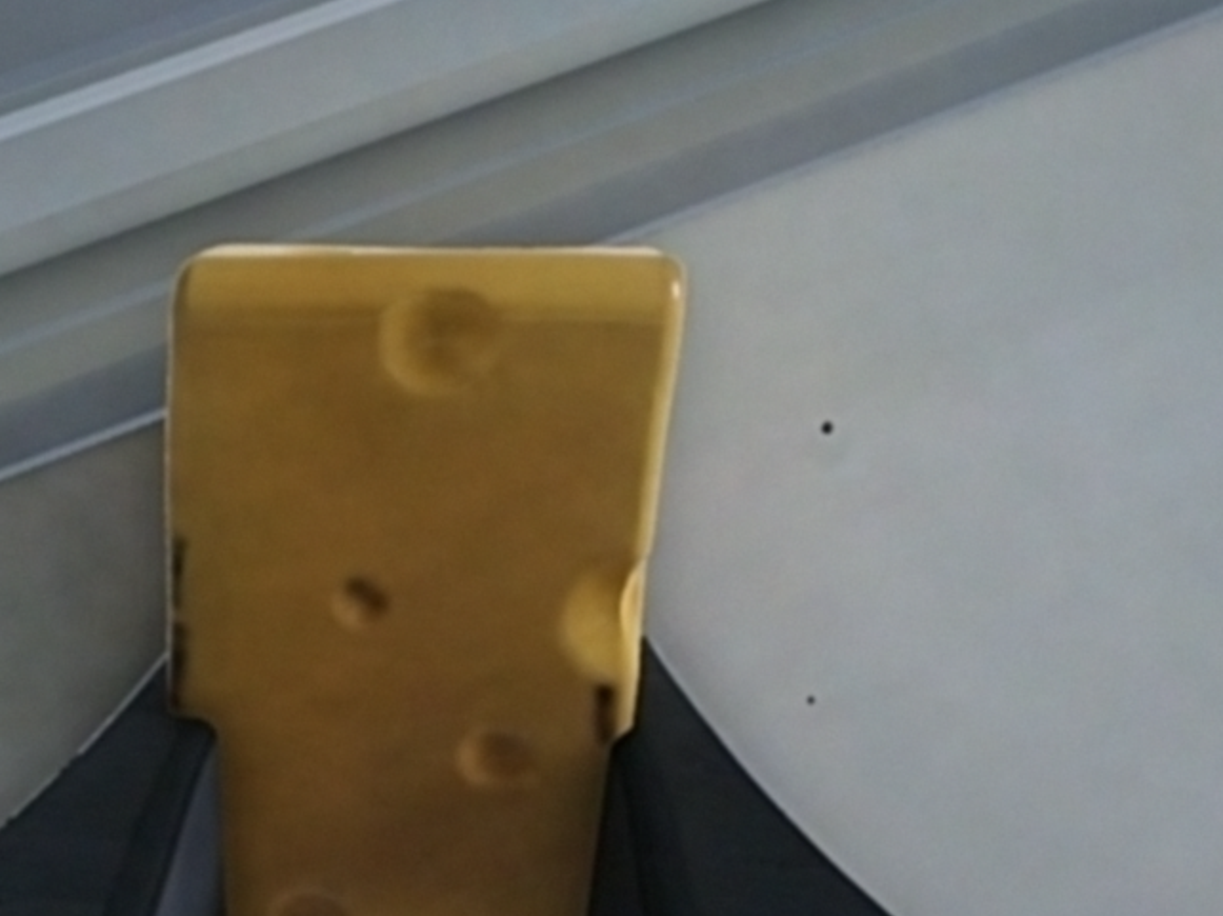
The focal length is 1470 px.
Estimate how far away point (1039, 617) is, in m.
0.142
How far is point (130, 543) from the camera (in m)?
0.140
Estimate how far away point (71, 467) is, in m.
0.141
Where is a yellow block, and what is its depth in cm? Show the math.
Location: (360, 593)
Edge pixels: (167, 651), (637, 655)
Span in the image = sqrt((637 - 167)**2 + (655 - 651)**2) = 470 px
True span ~ 3.2 cm
Depth = focal length * true span / span in the image = 1470 * 3.2 / 470 = 10.0 cm
